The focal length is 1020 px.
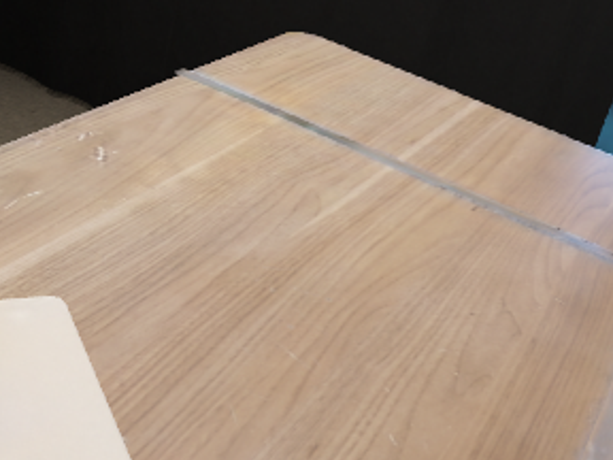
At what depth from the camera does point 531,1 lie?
2137 mm

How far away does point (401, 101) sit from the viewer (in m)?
1.001

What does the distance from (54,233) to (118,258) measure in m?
0.047

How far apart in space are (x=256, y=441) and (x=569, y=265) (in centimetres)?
34.5

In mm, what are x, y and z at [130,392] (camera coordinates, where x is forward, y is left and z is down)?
(551, 93, 87)

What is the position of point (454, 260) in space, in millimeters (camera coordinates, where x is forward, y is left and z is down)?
(750, -109, 23)

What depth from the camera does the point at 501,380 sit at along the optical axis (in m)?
0.634

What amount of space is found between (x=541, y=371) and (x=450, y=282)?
10.1 centimetres

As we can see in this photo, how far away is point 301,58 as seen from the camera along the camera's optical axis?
1041 millimetres

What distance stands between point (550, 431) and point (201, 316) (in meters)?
0.219

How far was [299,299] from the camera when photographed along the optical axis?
0.662m

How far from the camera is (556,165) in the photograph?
94.8cm

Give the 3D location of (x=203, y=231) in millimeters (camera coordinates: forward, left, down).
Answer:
(709, 71, 1)

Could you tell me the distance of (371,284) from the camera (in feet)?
2.287

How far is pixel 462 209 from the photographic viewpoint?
825 millimetres

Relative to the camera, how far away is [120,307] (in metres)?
0.613

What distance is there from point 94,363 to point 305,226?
226mm

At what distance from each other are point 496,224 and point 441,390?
239 millimetres
